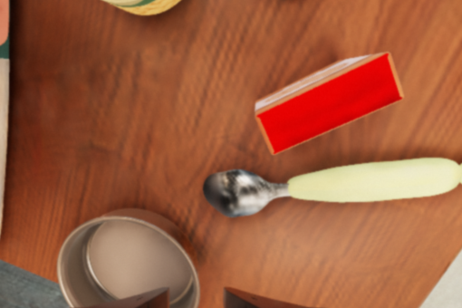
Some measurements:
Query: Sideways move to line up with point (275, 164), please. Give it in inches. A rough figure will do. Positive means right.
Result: +2
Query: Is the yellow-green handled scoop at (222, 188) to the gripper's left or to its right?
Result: right
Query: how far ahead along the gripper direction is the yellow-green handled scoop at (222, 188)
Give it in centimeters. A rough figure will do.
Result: 2
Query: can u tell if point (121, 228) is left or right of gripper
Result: left
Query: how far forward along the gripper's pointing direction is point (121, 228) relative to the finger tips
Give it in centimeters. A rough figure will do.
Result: 5
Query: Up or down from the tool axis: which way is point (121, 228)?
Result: up
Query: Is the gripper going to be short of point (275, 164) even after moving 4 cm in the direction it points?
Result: Nope.
